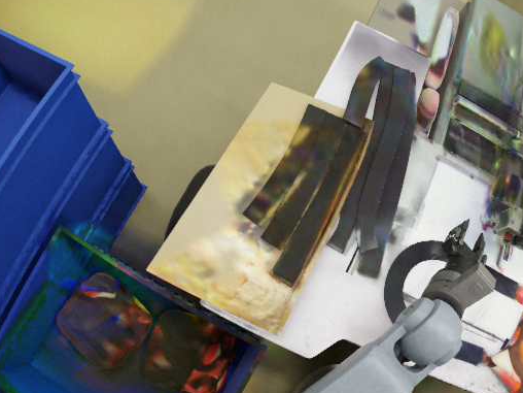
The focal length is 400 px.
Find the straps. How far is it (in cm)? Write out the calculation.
Location: (298, 179)
Endpoints: (278, 164), (316, 187)
Span in the image = sqrt((316 - 278)^2 + (187 - 164)^2) = 44 px
Real span: about 11.0 cm
Distance = focal length * real span / span in the image = 400 * 11.0 / 44 = 100.0 cm
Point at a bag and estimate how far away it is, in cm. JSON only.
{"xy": [190, 366], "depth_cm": 122.6}
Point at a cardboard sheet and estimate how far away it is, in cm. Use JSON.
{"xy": [194, 261], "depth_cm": 89.6}
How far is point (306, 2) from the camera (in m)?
2.358
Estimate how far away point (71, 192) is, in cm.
120.6
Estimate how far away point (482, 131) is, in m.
1.008
